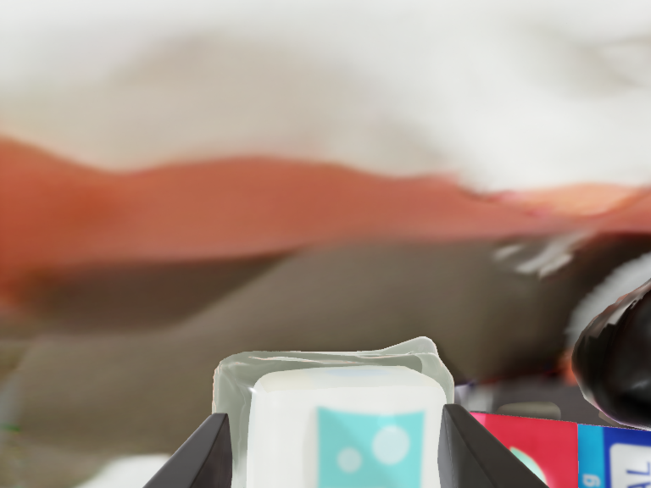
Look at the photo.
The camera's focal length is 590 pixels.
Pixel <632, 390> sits 15.3 cm from the camera.
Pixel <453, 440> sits 9.8 cm from the camera.
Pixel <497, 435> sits 18.7 cm from the camera.
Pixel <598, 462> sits 17.7 cm from the camera.
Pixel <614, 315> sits 16.7 cm from the camera.
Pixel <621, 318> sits 16.1 cm from the camera.
